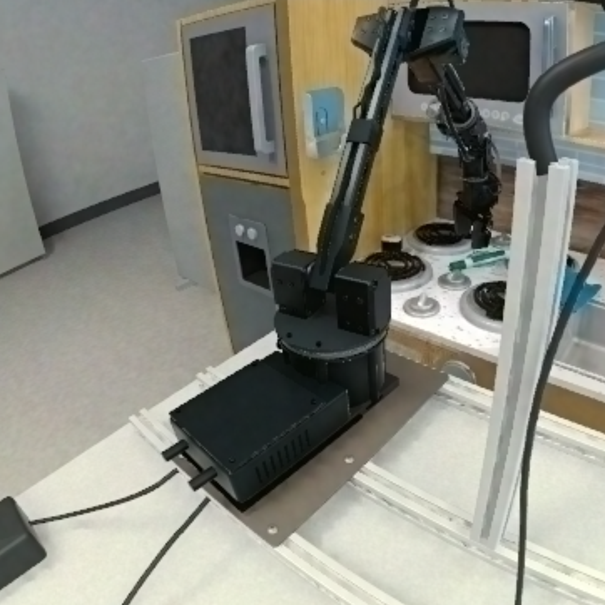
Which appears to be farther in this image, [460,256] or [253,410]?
[460,256]

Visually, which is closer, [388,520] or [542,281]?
[542,281]

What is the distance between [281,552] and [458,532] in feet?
0.401

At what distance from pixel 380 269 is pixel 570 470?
23.0 cm

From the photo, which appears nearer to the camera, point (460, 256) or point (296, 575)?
point (296, 575)

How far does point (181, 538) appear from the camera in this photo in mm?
339

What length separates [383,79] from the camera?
373 mm

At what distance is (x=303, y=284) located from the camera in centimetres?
38.6

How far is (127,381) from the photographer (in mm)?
1621

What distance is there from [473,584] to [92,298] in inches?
89.70

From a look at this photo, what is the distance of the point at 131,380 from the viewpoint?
5.341 ft

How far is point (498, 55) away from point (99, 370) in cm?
163.8

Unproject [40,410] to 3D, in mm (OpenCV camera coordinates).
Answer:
(-942, 375, 1523)

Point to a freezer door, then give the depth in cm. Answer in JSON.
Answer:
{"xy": [251, 61], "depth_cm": 61.8}

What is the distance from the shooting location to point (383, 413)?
40.3 centimetres

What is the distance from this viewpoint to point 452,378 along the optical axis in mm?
433

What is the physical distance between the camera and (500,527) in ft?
0.843

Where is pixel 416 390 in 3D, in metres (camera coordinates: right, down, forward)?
(0.103, 0.080, 0.423)
